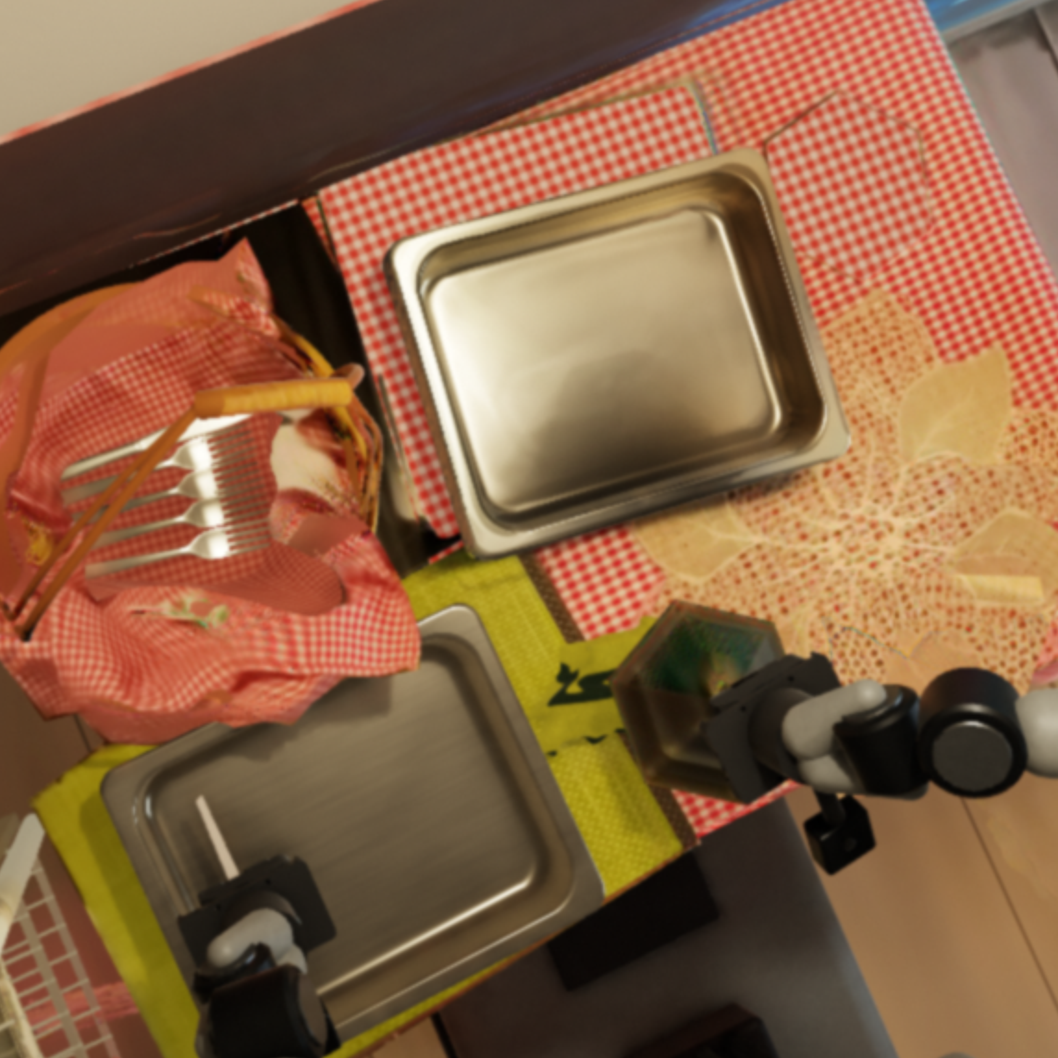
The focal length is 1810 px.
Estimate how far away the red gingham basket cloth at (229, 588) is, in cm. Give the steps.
Physical size ≈ 28.6 cm
Endpoints: (17, 682), (368, 527)
Size in the image = √((368 - 17)² + (682 - 527)²) = 384 px
Depth = focal length × physical size / size in the image = 1810 × 28.6 / 384 = 134.8 cm
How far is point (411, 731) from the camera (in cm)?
147.5
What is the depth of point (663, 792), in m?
1.50
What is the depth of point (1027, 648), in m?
1.56
